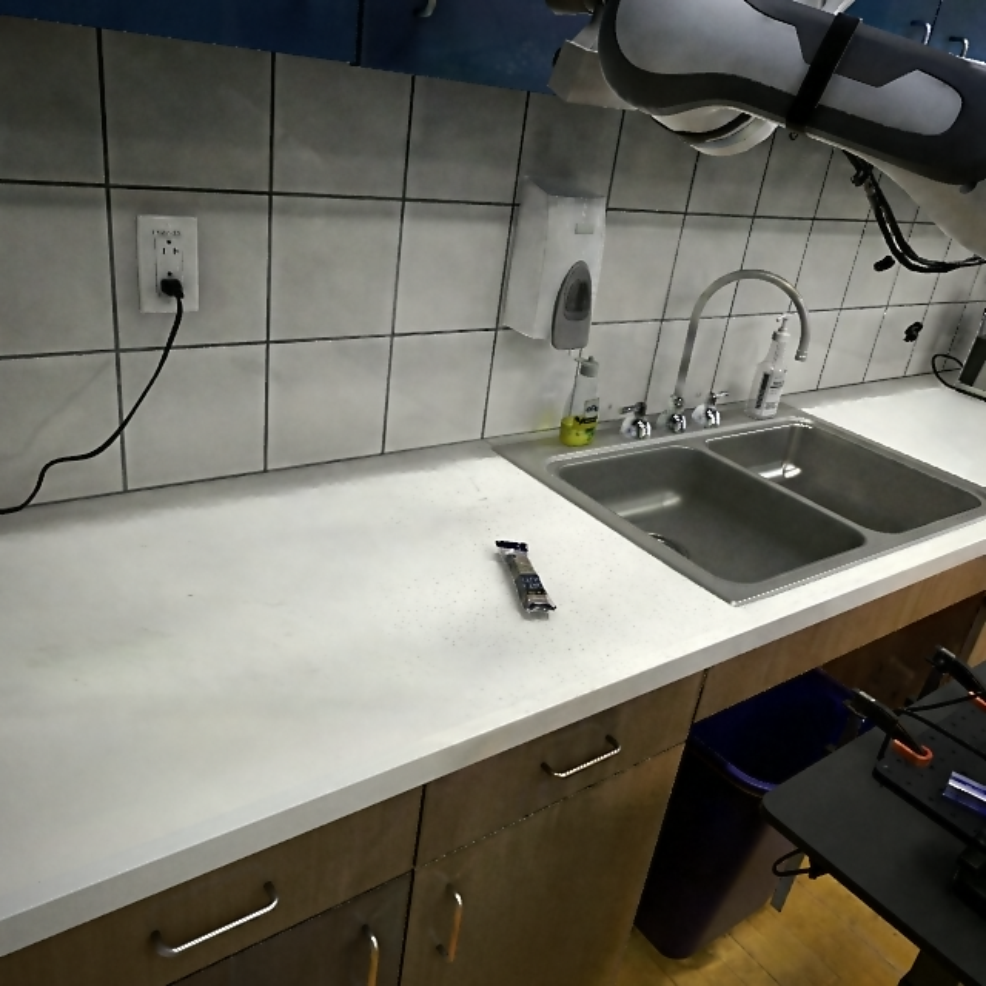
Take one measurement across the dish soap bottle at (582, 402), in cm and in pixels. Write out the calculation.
Real size ≈ 12.6 cm
Edges: (574, 446), (588, 377)
Apparent size = √((588 - 574)² + (446 - 377)²) = 70 px
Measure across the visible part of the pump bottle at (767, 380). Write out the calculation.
Real size ≈ 16.5 cm
Edges: (757, 418), (779, 342)
Apparent size = √((779 - 757)² + (418 - 342)²) = 79 px
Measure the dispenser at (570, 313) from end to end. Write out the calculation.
Real size ≈ 14.1 cm
Edges: (570, 268), (570, 355)
Apparent size = 355 - 268 = 87 px
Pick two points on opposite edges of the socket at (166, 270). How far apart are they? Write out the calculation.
Real size ≈ 12.0 cm
Edges: (165, 216), (168, 312)
Apparent size = √((168 - 165)² + (312 - 216)²) = 96 px
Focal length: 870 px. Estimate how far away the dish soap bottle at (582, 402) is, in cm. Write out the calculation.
Depth = focal length · real size / apparent size = 870 · 12.6 / 70 = 156.6 cm
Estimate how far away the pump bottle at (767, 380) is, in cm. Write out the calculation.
Depth = focal length · real size / apparent size = 870 · 16.5 / 79 = 181.7 cm
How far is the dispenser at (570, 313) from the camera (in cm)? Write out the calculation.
Depth = focal length · real size / apparent size = 870 · 14.1 / 87 = 141.0 cm
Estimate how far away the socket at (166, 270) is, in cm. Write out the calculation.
Depth = focal length · real size / apparent size = 870 · 12.0 / 96 = 108.8 cm
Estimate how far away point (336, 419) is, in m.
1.345
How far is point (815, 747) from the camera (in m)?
1.675
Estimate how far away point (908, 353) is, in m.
2.318
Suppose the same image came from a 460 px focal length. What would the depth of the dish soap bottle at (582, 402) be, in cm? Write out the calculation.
Depth = focal length · real size / apparent size = 460 · 12.6 / 70 = 82.8 cm
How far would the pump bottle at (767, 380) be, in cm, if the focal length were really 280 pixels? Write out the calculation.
Depth = focal length · real size / apparent size = 280 · 16.5 / 79 = 58.5 cm
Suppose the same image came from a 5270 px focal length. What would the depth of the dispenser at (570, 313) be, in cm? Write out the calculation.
Depth = focal length · real size / apparent size = 5270 · 14.1 / 87 = 854.1 cm
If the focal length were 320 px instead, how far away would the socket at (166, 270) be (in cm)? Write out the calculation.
Depth = focal length · real size / apparent size = 320 · 12.0 / 96 = 40.0 cm
